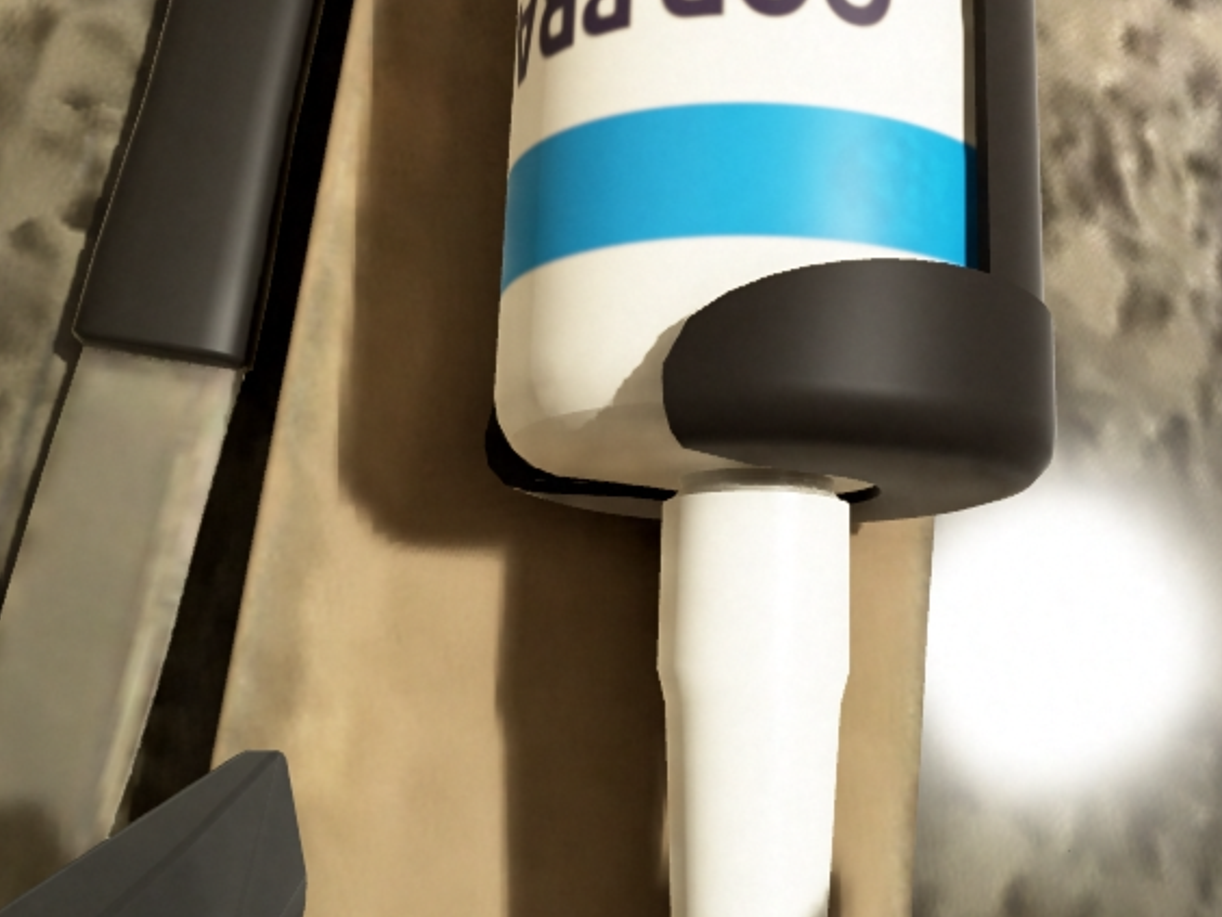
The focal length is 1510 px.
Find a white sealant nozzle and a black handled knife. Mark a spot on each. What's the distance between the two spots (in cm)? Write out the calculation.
White sealant nozzle: at (744, 660), depth: about 12.5 cm
Black handled knife: at (224, 198), depth: about 16.8 cm
Difference across the image: about 7.4 cm
Depth difference = 16.8 - 12.5 = 4.3 cm
Distance = sqrt(difference across the image^2 + depth difference^2) = sqrt(7.4^2 + 4.3^2) = 8.6 cm
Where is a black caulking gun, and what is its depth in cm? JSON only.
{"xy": [906, 393], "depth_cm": 11.5}
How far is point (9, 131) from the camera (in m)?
0.174
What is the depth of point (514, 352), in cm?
12.7
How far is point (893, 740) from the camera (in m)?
0.161
